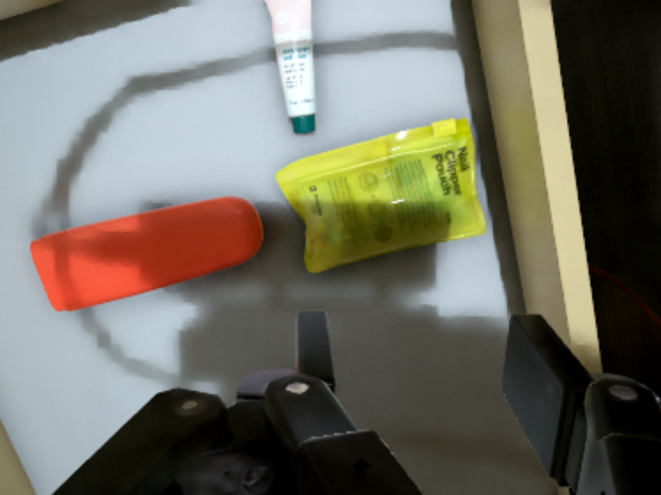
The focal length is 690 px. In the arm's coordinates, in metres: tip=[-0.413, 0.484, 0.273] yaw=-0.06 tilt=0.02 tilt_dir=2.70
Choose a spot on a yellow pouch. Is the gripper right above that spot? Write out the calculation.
Yellow pouch: at (366, 200)
Spot straight below the gripper: (365, 191)
Offset right in the image ≈ 0.000 m
Offset up in the image ≈ -0.004 m
Image right, in the arm's axes = (cos(yaw), sin(yaw)) = (cos(-0.06), sin(-0.06)) = (0.998, -0.060)
Image up, in the arm's axes = (-sin(yaw), cos(yaw)) = (0.060, 0.998)
Move = offset right × image right + offset up × image up = 0.000 × (0.998, -0.060) + (-0.004) × (0.060, 0.998) = (0.000, -0.004) m
New position = tip + move = (-0.413, 0.484) + (0.000, -0.004) = (-0.413, 0.480) m
Length of the move = √(0.000² + (-0.004)²) = 0.004 m
Lined up (within 0.02 m)? 0.004 < 0.02, so yes
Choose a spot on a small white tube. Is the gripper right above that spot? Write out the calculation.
Small white tube: at (299, 101)
Spot straight below the gripper: (365, 191)
Offset right in the image ≈ -0.034 m
Offset up in the image ≈ 0.042 m
Image right, in the arm's axes = (cos(yaw), sin(yaw)) = (cos(-0.06), sin(-0.06)) = (0.998, -0.060)
Image up, in the arm's axes = (-sin(yaw), cos(yaw)) = (0.060, 0.998)
Move = offset right × image right + offset up × image up = -0.034 × (0.998, -0.060) + 0.042 × (0.060, 0.998) = (-0.031, 0.044) m
New position = tip + move = (-0.413, 0.484) + (-0.031, 0.044) = (-0.444, 0.528) m
Length of the move = √((-0.031)² + 0.044²) = 0.054 m
Lined up (within 0.02 m)? 0.054 ≥ 0.02, so no
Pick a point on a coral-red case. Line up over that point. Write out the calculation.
Coral-red case: at (91, 267)
Spot straight below the gripper: (365, 191)
Offset right in the image ≈ -0.140 m
Offset up in the image ≈ -0.044 m
Image right, in the arm's axes = (cos(yaw), sin(yaw)) = (cos(-0.06), sin(-0.06)) = (0.998, -0.060)
Image up, in the arm's axes = (-sin(yaw), cos(yaw)) = (0.060, 0.998)
Move = offset right × image right + offset up × image up = -0.140 × (0.998, -0.060) + (-0.044) × (0.060, 0.998) = (-0.142, -0.036) m
New position = tip + move = (-0.413, 0.484) + (-0.142, -0.036) = (-0.555, 0.448) m
Length of the move = √((-0.142)² + (-0.036)²) = 0.146 m
Lined up before moving (within 0.02 m)? 0.146 ≥ 0.02, so no
